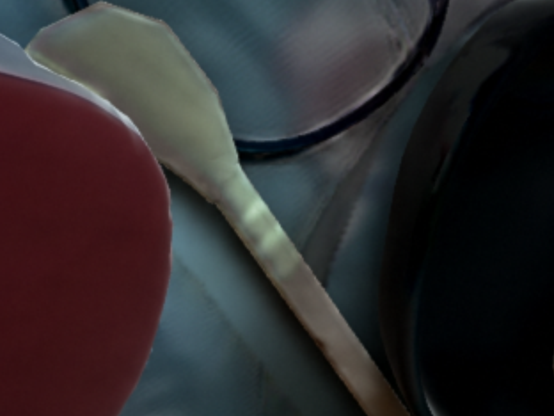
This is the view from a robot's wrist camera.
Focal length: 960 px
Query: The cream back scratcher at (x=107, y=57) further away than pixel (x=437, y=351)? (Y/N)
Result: N.
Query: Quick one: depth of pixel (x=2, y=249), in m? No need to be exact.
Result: 0.25 m.
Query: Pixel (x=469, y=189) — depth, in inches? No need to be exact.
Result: 14 in.
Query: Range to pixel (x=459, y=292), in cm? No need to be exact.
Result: 38 cm.
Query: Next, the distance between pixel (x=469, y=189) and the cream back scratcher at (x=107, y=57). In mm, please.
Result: 145 mm.
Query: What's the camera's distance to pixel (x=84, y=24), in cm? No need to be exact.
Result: 31 cm.
